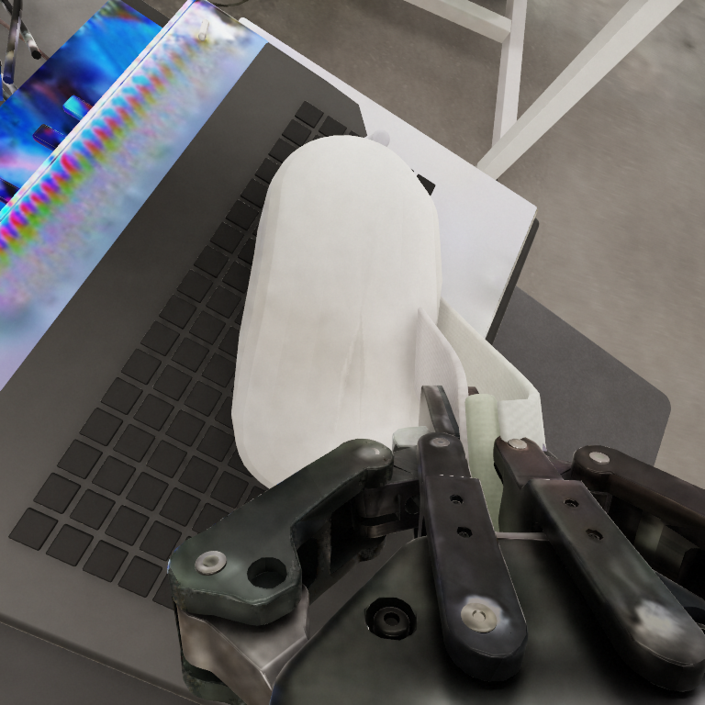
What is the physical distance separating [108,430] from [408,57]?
1.605 meters

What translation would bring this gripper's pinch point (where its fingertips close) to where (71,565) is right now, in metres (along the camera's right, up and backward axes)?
(-0.172, -0.085, -0.076)

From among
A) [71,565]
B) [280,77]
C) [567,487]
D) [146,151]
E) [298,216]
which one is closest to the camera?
[567,487]

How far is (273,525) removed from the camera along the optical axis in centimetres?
9.6

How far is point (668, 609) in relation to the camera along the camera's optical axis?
75 mm

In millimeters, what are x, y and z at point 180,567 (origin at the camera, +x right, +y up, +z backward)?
(-29, -37, -86)

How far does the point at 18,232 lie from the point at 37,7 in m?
0.300

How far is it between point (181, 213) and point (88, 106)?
91 mm

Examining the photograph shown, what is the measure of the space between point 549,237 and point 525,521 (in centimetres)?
159.3

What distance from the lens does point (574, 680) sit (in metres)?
0.070

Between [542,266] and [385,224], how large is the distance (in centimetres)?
139.8

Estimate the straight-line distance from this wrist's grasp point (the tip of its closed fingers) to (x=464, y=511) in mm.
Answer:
80

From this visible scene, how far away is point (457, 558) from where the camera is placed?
0.273 ft

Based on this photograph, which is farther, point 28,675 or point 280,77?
point 280,77

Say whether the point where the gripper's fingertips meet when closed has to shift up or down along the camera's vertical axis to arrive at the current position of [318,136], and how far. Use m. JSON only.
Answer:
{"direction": "up", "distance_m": 0.171}

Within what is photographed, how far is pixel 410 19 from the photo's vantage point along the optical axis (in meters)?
1.570

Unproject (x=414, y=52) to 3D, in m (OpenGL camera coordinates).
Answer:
(0.190, 0.921, -1.544)

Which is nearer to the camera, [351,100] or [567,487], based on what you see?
[567,487]

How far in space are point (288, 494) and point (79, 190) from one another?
268 mm

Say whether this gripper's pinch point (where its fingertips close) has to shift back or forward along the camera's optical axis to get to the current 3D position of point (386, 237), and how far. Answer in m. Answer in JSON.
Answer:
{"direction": "forward", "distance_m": 0.065}

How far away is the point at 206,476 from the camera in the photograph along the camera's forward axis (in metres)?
0.277

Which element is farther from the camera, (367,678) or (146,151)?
(146,151)

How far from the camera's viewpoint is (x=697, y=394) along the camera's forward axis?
5.189ft

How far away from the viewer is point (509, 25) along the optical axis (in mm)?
1400

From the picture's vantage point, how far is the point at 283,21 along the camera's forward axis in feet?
4.669

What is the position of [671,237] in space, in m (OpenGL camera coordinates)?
(1.083, 0.391, -1.706)

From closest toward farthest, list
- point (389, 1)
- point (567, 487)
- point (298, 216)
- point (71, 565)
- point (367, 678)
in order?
point (367, 678), point (567, 487), point (298, 216), point (71, 565), point (389, 1)
